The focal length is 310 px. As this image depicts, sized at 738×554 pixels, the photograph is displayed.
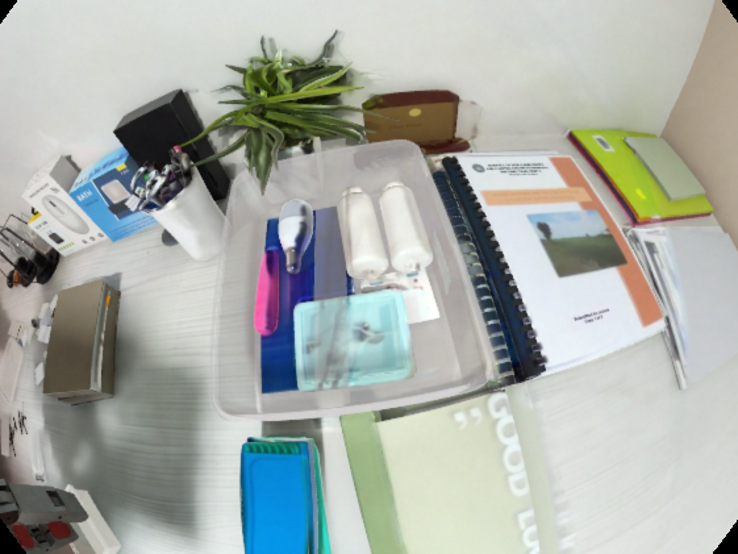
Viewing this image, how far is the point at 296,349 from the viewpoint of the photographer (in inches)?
11.78

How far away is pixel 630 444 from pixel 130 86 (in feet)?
2.63

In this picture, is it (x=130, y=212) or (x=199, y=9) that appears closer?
(x=199, y=9)

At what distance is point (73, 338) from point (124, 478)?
0.692 feet

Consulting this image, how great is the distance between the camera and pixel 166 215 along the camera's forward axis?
0.30 metres

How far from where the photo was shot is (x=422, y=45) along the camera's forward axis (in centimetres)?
33.2

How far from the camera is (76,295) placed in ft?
1.08

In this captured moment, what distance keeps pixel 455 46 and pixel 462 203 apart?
0.772ft

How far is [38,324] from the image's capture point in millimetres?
377

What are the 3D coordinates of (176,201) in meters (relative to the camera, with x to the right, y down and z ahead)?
(-0.223, -0.086, 0.300)

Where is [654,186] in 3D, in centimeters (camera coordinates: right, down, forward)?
(53.2, -16.5, 37.5)

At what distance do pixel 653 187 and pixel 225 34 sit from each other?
28.72 inches

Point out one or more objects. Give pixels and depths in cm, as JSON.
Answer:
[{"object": "grey-green rectangular slab", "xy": [664, 170], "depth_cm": 38.2}, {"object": "white product box", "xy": [57, 204], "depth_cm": 33.6}, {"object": "green plant", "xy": [299, 129], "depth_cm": 33.1}, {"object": "spiral bound white booklet", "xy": [517, 216], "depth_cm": 33.7}, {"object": "turquoise case", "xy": [382, 361], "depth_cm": 28.6}]

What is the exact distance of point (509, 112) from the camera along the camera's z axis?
436 mm

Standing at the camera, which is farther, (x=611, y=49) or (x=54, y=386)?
(x=611, y=49)

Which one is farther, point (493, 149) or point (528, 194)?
point (493, 149)

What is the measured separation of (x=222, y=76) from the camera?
326 mm

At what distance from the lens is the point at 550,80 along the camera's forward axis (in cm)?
37.9
